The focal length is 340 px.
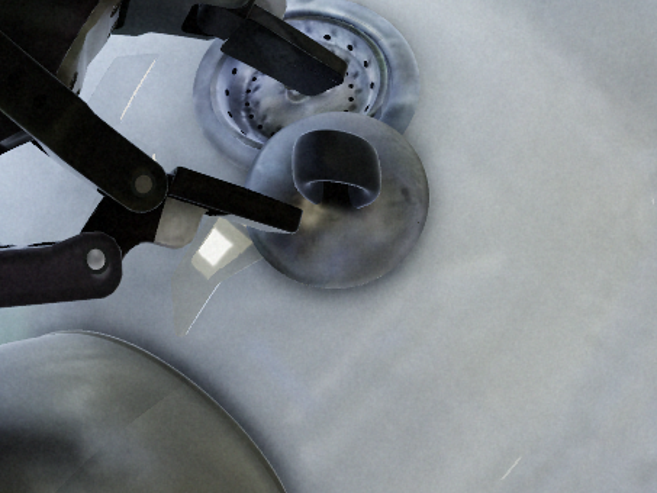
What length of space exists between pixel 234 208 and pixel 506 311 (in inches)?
4.86

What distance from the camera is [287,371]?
0.137 meters

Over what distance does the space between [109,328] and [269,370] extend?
80 millimetres

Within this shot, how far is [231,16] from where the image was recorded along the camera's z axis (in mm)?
80

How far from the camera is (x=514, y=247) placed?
14.2cm

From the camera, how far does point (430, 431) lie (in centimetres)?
13.3

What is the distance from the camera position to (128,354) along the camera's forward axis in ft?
0.393

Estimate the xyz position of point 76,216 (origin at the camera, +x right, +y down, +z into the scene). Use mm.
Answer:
(-129, -16, 143)

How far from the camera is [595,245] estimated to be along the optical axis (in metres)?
0.141

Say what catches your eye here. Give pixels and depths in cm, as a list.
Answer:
- round metal lid (356, 205): 12.3 cm

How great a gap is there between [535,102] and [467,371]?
5.66 inches

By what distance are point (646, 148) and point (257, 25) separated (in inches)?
8.26

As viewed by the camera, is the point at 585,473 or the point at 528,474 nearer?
the point at 585,473

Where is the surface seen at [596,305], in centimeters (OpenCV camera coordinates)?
(13.7, 3.0, 13.7)

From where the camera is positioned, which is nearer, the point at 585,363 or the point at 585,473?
the point at 585,473

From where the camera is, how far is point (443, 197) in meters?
0.145

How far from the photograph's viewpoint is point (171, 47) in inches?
6.07

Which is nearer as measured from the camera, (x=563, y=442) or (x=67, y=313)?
(x=563, y=442)
